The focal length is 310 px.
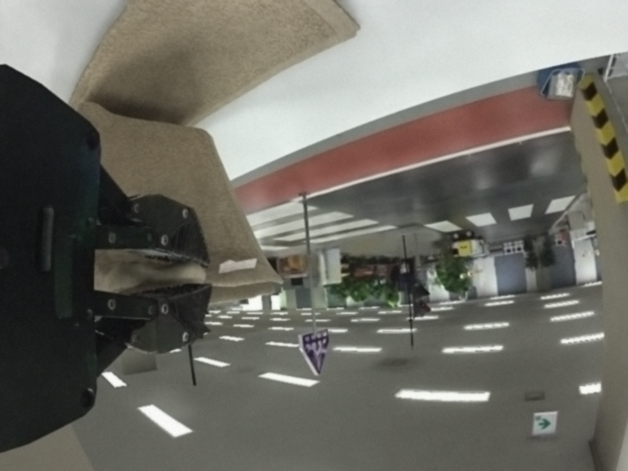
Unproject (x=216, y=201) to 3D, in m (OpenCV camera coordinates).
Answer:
(-0.087, -0.030, 0.267)

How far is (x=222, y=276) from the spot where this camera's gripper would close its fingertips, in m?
0.017

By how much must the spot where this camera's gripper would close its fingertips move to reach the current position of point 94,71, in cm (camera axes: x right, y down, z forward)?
(-13.9, -18.5, 2.2)

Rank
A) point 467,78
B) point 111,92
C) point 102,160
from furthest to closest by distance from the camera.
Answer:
point 467,78
point 111,92
point 102,160

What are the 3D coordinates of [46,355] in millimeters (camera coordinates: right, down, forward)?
(-60, 27, 48)

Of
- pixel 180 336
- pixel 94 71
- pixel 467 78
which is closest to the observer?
pixel 180 336

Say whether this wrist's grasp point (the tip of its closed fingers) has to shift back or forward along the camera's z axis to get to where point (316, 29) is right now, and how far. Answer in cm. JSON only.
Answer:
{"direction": "forward", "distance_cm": 2.9}

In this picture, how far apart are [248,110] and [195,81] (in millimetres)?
98

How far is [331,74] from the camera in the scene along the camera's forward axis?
31.0 cm

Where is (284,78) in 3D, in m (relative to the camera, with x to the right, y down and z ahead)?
(-0.032, -0.172, 0.309)

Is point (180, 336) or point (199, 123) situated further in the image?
point (199, 123)

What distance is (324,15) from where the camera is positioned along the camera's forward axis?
0.683 ft

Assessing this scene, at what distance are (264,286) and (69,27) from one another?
0.297 meters

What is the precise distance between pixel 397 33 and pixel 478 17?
82mm

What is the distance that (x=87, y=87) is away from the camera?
23.9 centimetres

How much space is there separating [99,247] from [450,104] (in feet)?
6.751

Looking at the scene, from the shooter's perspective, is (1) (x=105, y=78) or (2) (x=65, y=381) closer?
(2) (x=65, y=381)

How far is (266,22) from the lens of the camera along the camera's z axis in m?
0.210

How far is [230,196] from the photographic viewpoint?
28.9cm

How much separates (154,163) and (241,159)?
27.6 centimetres

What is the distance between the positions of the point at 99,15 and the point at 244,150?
1.054ft

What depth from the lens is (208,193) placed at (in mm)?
267

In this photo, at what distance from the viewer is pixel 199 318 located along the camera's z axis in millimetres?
163

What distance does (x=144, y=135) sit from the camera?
0.838 ft

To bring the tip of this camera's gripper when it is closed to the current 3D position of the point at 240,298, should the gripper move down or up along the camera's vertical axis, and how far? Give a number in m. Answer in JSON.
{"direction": "down", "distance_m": 0.023}

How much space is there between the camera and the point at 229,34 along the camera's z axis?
0.714 ft

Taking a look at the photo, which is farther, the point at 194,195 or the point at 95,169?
the point at 194,195
